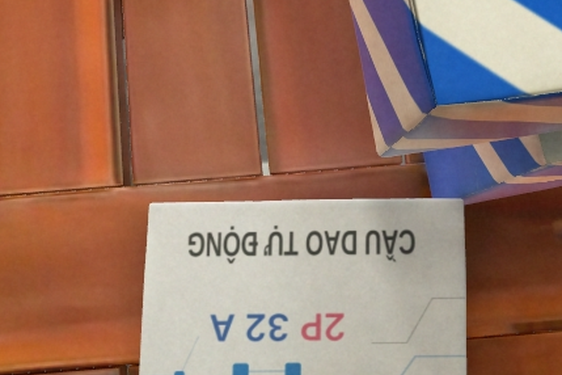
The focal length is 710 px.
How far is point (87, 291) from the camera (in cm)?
20.2
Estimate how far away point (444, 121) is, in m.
0.082
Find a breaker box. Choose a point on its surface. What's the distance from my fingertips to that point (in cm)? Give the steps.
Where the fingertips would meet: at (279, 362), depth ≈ 10.7 cm
Breaker box: at (298, 346), depth ≈ 16.4 cm
Ahead = object depth - fingertip depth = 16.4 - 10.7 = 5.7 cm
Right of the fingertips ≈ 0.3 cm
Down from the fingertips ≈ 1.5 cm
Distance = sqrt(ahead^2 + right^2 + down^2) = sqrt(5.7^2 + 0.3^2 + 1.5^2) = 5.9 cm
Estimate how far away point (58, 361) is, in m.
0.198
